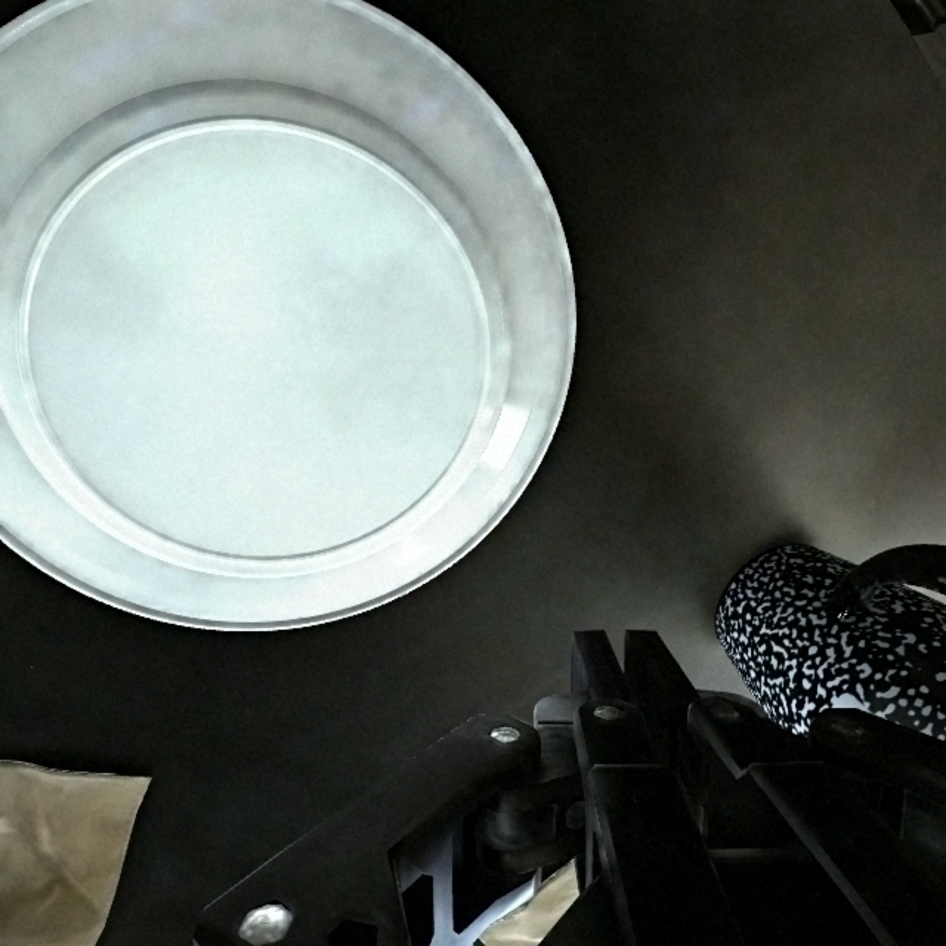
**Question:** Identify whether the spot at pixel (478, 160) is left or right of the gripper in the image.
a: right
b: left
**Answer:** b

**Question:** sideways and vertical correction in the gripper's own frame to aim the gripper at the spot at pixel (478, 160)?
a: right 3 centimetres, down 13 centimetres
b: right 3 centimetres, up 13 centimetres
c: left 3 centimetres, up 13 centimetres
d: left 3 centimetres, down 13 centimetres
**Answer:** c

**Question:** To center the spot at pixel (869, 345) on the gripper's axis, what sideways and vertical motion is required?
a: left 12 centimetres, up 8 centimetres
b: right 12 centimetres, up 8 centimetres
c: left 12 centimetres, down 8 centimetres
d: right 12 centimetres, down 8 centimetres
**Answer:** b

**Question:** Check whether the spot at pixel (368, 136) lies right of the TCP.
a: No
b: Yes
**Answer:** a

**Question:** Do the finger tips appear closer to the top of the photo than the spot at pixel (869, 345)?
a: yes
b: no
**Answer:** b

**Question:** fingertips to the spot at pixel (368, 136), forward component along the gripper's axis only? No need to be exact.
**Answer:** 4 centimetres

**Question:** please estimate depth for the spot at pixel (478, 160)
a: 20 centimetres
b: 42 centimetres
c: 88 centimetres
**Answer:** a

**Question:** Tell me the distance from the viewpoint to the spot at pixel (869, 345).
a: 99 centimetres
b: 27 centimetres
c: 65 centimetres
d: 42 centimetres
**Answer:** b

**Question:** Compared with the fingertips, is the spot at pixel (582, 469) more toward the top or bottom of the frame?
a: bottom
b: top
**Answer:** b

